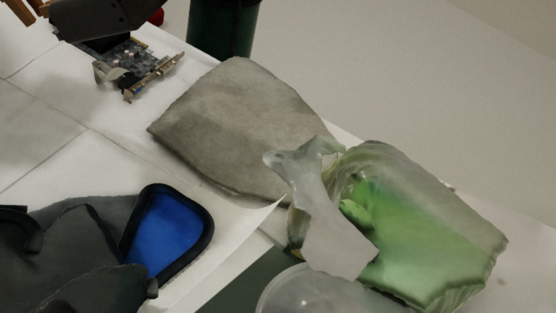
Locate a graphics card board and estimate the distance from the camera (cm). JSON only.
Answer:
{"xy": [128, 61], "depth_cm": 103.7}

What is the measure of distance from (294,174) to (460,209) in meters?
0.183

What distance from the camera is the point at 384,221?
30.86 inches

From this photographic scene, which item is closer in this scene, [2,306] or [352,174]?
[2,306]

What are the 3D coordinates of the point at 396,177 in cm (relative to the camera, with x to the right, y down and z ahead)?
(12.1, 2.2, 81.7)

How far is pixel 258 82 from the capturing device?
3.376 ft

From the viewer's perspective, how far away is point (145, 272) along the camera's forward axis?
710 mm

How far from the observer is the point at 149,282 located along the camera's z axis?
2.308ft

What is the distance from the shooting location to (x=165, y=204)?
0.864 m

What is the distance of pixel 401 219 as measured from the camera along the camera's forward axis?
2.584 feet

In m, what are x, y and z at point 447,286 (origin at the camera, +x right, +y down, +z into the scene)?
(0.161, 0.123, 0.757)

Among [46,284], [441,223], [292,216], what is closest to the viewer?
[46,284]

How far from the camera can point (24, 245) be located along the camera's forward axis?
763mm

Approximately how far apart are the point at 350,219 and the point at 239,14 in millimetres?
743

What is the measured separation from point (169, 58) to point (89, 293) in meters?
0.437

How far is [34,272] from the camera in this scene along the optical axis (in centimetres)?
74.6

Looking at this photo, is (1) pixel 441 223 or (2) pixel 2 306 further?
(1) pixel 441 223

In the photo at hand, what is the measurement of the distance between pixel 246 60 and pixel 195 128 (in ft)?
0.538
